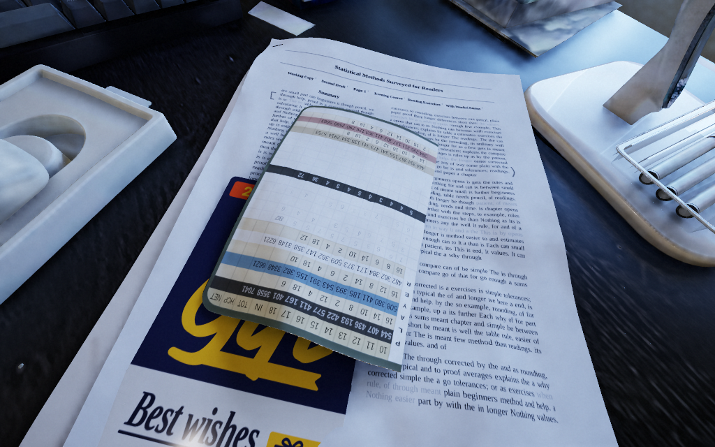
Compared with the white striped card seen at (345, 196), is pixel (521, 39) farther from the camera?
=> yep
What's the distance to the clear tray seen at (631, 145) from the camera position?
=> 0.193 meters
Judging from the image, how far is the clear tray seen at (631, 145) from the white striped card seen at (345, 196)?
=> 0.200 meters
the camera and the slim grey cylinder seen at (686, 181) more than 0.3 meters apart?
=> nope
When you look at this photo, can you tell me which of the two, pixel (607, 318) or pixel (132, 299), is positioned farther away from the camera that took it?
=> pixel (607, 318)
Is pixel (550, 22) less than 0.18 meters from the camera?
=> nope
